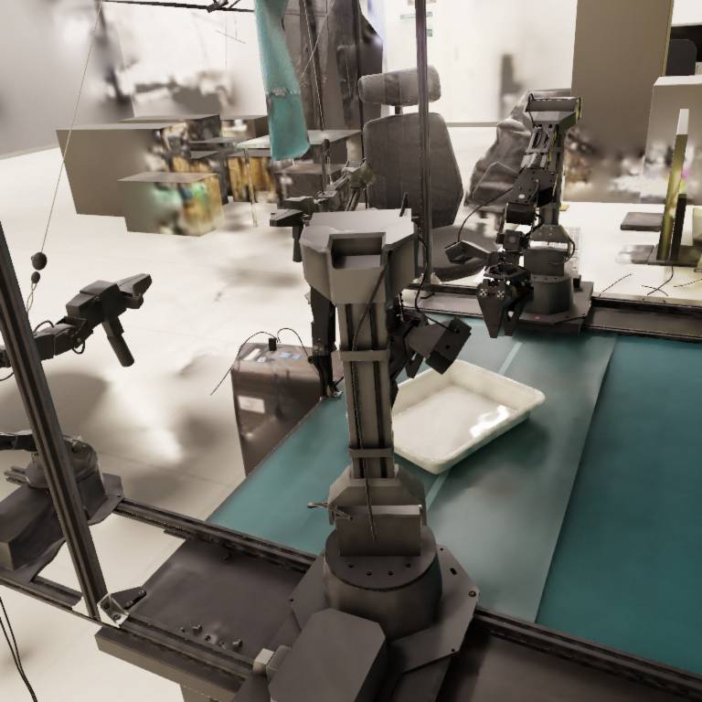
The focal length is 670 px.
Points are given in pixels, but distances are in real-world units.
Input: distance between the point at (471, 351) and the point at (595, 488)? Roughly is fine.
Output: 49cm
Input: In this picture, how far from the camera is the point at (295, 388)? Roughly is fine.
Output: 193cm
Input: Taking depth into account, what's the distance between the point at (602, 607) and the point at (549, 111)? Roughly is fine.
Output: 93cm
